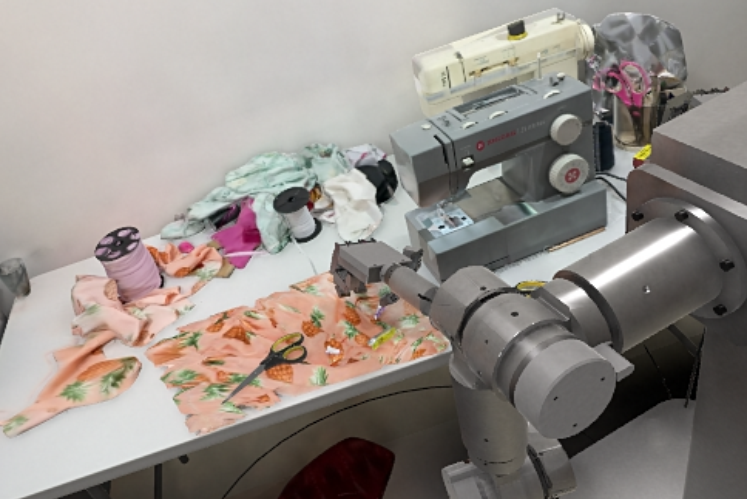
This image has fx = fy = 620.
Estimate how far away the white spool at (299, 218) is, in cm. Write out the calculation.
True size ~ 14.1 cm
Endpoints: (286, 188), (309, 240)
Apparent size = sqrt((309 - 286)**2 + (240 - 188)**2) = 57 px
Distance from the camera = focal length * true size / apparent size = 620 * 14.1 / 57 = 153.4 cm
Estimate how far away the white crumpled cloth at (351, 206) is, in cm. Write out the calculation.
True size ~ 15.4 cm
Endpoints: (320, 220), (376, 196)
Apparent size = sqrt((376 - 320)**2 + (220 - 196)**2) = 61 px
Distance from the camera = focal length * true size / apparent size = 620 * 15.4 / 61 = 156.5 cm
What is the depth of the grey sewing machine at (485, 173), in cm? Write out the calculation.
True size ~ 37.5 cm
Endpoints: (413, 201), (592, 132)
Apparent size = sqrt((592 - 413)**2 + (201 - 132)**2) = 192 px
Distance from the camera = focal length * true size / apparent size = 620 * 37.5 / 192 = 121.1 cm
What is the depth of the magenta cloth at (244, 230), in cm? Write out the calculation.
True size ~ 12.4 cm
Endpoints: (224, 254), (256, 217)
Apparent size = sqrt((256 - 224)**2 + (254 - 217)**2) = 49 px
Distance from the camera = focal length * true size / apparent size = 620 * 12.4 / 49 = 156.9 cm
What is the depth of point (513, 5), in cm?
158.7
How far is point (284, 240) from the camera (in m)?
1.536
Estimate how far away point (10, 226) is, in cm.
165.2
